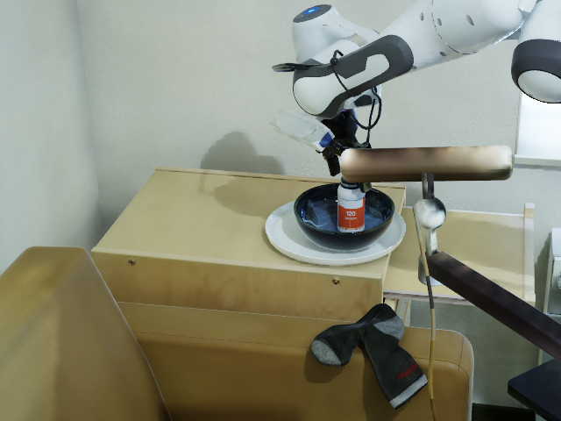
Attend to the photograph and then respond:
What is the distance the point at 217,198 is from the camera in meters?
2.064

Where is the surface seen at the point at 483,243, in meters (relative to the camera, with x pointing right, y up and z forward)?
(0.391, -0.063, 1.948)

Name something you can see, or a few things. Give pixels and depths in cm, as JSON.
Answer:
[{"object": "dark blue bowl", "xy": [380, 210], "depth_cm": 190.1}, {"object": "dark grey socks", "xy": [373, 331], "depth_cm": 162.3}]

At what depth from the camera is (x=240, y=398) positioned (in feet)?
5.620

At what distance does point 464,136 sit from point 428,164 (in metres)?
1.144

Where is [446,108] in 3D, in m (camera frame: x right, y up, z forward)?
(0.348, 0.214, 2.119)

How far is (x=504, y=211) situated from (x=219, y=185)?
621 mm

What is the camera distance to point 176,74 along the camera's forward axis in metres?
2.217

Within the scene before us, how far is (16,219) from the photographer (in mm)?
1985

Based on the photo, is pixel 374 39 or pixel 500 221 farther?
pixel 500 221

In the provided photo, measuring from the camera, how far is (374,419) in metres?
1.670

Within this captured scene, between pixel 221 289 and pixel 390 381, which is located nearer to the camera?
pixel 390 381

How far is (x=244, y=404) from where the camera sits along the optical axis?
1717mm

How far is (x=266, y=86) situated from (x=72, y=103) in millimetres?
427

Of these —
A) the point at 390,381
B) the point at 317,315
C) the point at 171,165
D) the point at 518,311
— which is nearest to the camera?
the point at 518,311

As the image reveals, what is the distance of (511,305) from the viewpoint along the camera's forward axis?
3.137 ft

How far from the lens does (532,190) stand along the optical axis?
215.8cm

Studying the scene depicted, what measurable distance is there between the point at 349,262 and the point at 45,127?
2.368 feet
